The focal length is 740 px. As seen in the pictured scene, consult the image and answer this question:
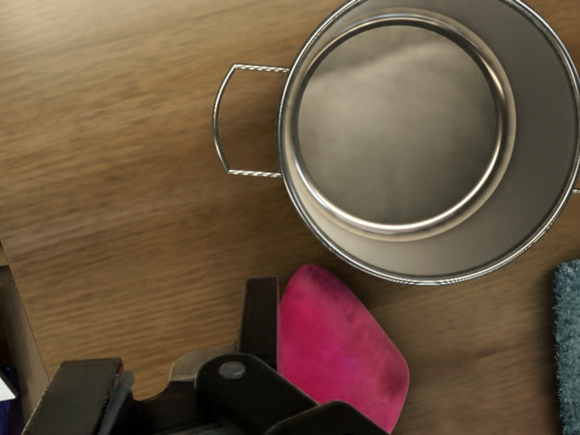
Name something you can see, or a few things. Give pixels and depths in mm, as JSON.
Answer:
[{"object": "silver metal pot", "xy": [422, 183], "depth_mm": 295}]

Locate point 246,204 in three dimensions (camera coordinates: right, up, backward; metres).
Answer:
(-0.017, 0.005, -0.295)

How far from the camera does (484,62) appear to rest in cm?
28.7

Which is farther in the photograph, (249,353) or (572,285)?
(572,285)

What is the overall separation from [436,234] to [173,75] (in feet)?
0.392

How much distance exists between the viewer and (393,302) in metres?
0.303

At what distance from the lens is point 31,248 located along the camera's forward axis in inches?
11.65

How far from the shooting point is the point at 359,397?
263mm

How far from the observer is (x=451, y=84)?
0.947ft

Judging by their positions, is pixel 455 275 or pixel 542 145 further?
pixel 542 145

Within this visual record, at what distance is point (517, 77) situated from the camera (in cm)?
27.1

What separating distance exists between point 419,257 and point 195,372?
0.485ft

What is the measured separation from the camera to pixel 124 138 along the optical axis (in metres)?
0.290

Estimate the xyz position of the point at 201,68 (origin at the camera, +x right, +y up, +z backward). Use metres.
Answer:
(-0.034, 0.057, -0.286)

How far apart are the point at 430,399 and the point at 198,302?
10.4 centimetres

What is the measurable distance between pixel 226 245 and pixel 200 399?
183mm

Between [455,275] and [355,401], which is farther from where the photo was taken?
[355,401]

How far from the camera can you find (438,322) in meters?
0.305
